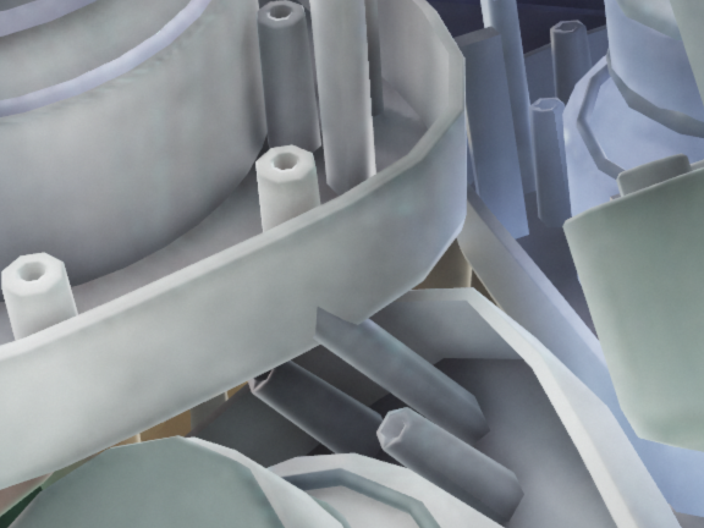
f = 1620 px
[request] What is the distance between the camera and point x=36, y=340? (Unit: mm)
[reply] Approx. 152 mm.
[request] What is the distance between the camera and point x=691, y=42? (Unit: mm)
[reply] Approx. 119 mm.
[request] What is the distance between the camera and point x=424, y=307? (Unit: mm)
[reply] Approx. 186 mm.
